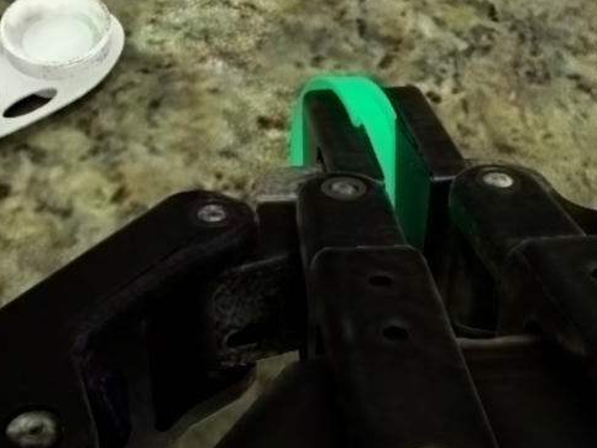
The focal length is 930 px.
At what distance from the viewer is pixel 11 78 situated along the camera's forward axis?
0.710 ft

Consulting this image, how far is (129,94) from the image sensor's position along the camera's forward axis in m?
0.229

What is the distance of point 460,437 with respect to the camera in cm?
8.0

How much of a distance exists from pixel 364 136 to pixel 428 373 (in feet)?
0.220

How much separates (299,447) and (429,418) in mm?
13

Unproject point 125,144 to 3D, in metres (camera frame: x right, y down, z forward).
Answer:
(-0.041, -0.019, 0.220)

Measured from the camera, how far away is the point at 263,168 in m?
0.220

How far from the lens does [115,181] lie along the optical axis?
0.214 m

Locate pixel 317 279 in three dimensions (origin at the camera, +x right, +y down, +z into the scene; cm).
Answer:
(0.2, 0.6, 10.3)

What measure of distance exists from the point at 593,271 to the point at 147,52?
16.0cm

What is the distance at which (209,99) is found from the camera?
0.231 metres

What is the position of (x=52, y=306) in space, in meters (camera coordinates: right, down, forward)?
(-0.027, 0.009, 0.100)

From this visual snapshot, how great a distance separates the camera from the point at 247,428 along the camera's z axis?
0.091 m

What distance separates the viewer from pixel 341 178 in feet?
0.425

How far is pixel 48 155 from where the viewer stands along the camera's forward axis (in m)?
0.216
